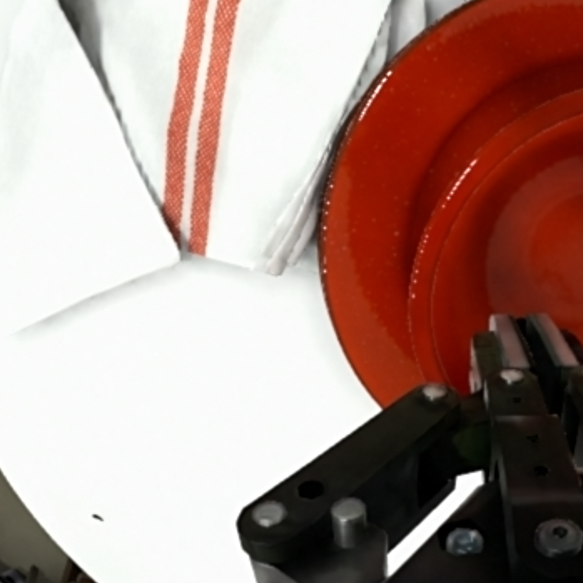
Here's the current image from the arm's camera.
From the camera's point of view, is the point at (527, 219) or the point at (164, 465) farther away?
point at (164, 465)
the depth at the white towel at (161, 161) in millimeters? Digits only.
248
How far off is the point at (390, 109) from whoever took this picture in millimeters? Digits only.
208
